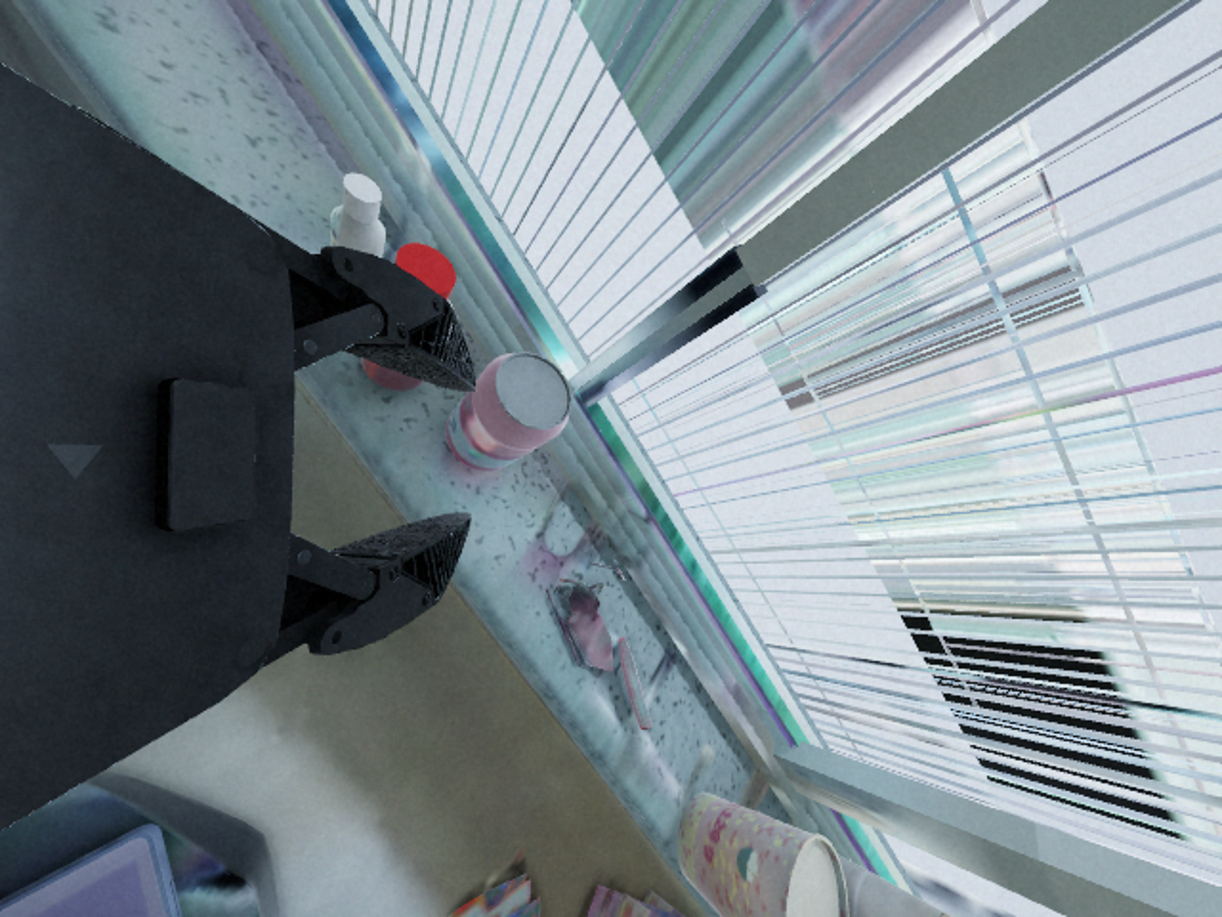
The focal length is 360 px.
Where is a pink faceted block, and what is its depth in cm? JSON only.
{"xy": [600, 644], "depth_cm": 33.3}
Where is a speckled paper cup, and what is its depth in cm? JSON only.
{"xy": [757, 860], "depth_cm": 28.7}
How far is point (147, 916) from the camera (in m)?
0.226
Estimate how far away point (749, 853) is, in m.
0.294
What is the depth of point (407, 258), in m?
0.197
